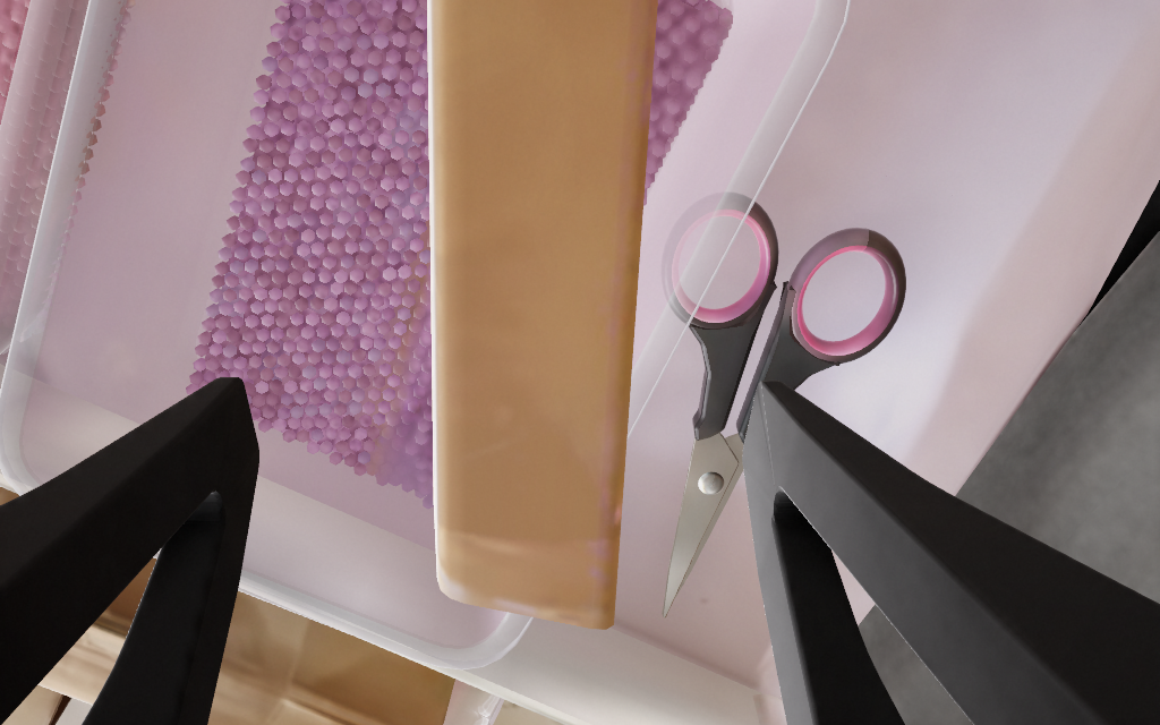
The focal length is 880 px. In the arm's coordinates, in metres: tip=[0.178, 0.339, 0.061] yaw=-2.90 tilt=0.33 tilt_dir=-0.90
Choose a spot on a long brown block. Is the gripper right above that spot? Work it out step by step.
Long brown block: at (513, 125)
Spot straight below the gripper: (532, 344)
Error right in the picture ≈ -0.003 m
Error up in the picture ≈ 0.034 m
Picture right, in the arm's axes = (cos(yaw), sin(yaw)) = (cos(-2.90), sin(-2.90)) = (-0.971, -0.239)
Picture up, in the arm's axes = (-sin(yaw), cos(yaw)) = (0.239, -0.971)
Move = error right × picture right + error up × picture up = -0.003 × (-0.971, -0.239) + 0.034 × (0.239, -0.971) = (0.011, -0.032) m
New position = tip + move = (0.178, 0.339) + (0.011, -0.032) = (0.189, 0.307) m
Length of the move = √(0.011² + (-0.032)²) = 0.034 m
Lined up (within 0.02 m)? 0.034 ≥ 0.02, so no
